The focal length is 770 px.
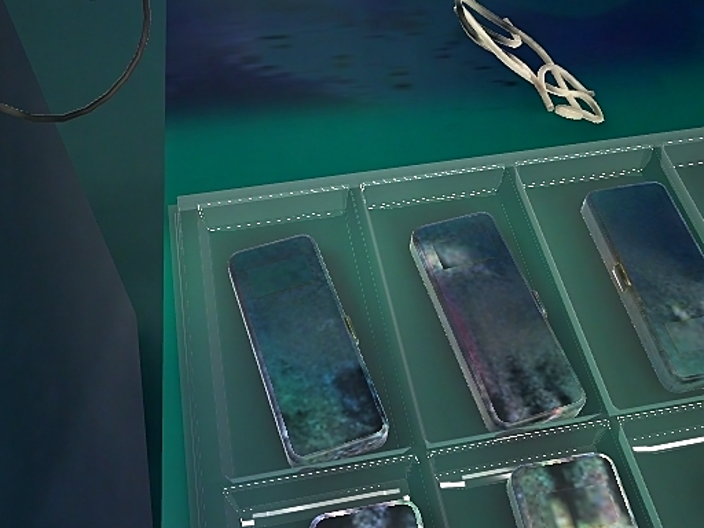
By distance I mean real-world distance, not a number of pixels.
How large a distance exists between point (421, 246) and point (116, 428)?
0.650m

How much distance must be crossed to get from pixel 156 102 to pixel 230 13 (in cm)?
104.6

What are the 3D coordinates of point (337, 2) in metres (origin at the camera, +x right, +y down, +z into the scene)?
(-0.010, -0.179, 0.522)

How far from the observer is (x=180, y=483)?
334 mm

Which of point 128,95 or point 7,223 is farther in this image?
point 128,95

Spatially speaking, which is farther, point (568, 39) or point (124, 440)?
point (124, 440)

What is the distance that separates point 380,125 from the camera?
45.7 cm

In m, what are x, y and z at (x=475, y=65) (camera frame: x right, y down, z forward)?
(0.079, -0.127, 0.489)

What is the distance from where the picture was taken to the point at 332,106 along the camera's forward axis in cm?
46.6

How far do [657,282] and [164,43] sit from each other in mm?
1420

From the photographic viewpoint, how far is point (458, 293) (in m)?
0.370

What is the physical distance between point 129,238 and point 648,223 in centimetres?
106.4

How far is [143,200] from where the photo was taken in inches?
53.75

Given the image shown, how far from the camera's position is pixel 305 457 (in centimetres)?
32.3

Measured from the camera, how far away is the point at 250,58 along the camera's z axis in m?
0.488

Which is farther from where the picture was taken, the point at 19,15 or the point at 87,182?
the point at 19,15

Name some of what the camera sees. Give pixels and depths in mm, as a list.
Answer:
- coiled cable (481, 30): 431 mm

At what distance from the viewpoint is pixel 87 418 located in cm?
77.8
